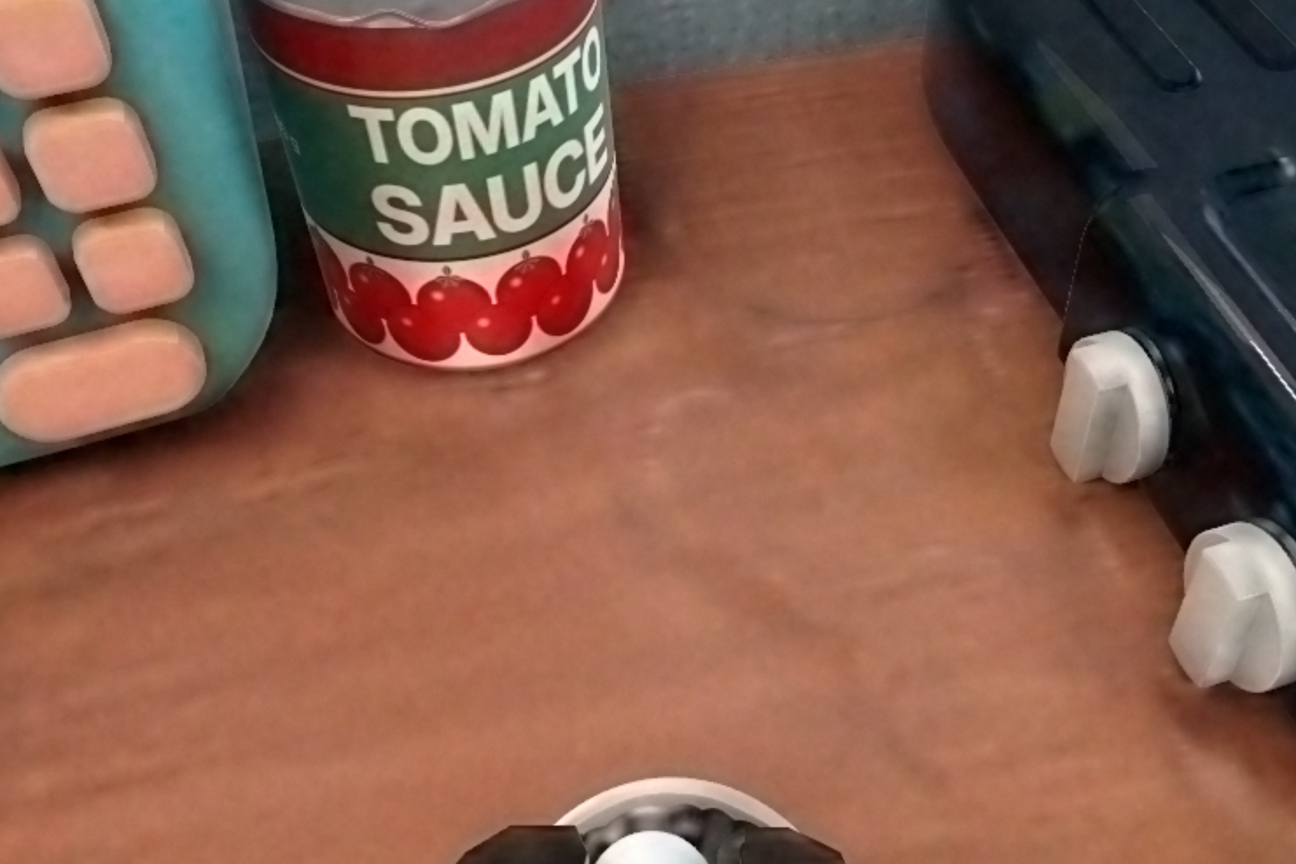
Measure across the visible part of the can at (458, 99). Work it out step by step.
Real span ≈ 6.2 cm
Opposite edges: (274, 114), (608, 88)
Span in the image = √((608 - 274)² + (114 - 88)²) = 335 px
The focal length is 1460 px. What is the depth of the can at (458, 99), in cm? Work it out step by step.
Distance = focal length × real span / span in the image = 1460 × 6.2 / 335 = 27.0 cm
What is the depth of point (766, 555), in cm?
27.5
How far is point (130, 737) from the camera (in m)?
0.25
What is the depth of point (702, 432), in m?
0.29
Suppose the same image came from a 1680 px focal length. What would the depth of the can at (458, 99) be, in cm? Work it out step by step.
Distance = focal length × real span / span in the image = 1680 × 6.2 / 335 = 31.1 cm
